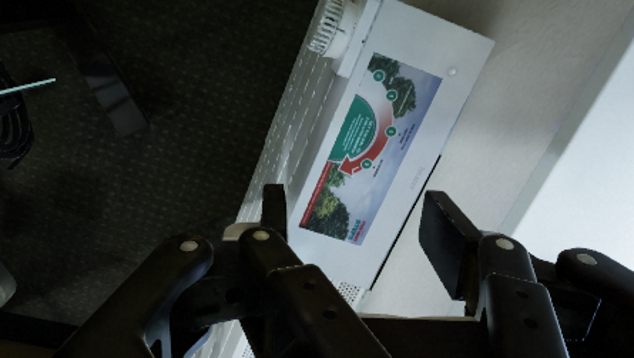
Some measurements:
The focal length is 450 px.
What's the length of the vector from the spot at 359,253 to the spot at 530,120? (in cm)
They're about 23.2 cm apart.
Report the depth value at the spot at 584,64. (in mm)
Looks like 332 mm.
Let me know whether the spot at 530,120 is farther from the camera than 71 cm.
No.
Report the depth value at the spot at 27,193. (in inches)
I'd say 41.7 in.
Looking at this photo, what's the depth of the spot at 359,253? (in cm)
Roughly 52.0 cm.
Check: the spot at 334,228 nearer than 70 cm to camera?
Yes.
